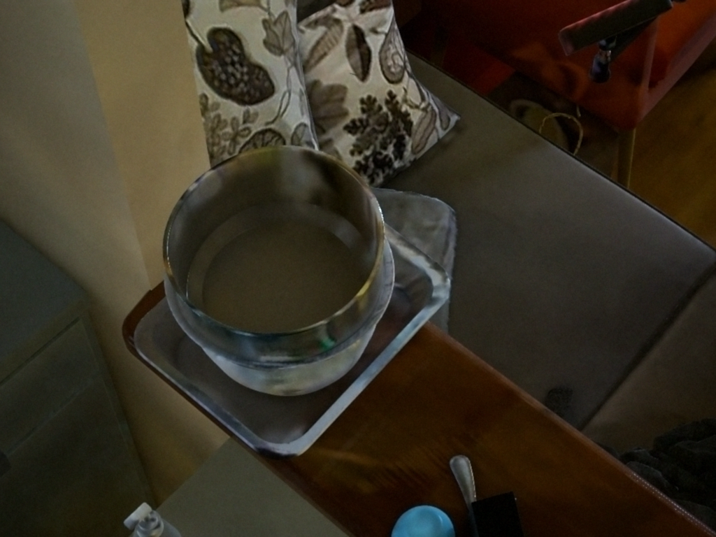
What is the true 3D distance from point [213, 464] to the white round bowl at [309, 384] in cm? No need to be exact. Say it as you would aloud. twenty-seven centimetres
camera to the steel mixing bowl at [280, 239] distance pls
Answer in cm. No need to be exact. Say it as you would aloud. one hundred fifty-five centimetres
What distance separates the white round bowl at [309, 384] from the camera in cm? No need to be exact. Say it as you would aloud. one hundred fifty centimetres
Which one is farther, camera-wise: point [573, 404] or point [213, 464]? point [573, 404]
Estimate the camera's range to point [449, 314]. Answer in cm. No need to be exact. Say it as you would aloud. two hundred thirty-seven centimetres
